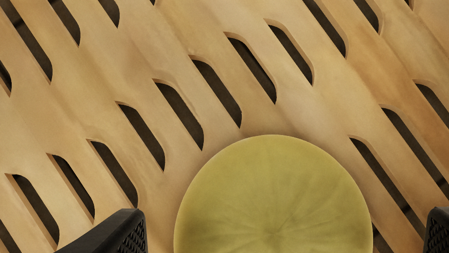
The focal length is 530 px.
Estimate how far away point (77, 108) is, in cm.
17.0
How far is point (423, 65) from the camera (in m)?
0.17
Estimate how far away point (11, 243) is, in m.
0.19
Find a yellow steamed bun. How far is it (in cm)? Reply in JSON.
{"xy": [261, 240], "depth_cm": 12.8}
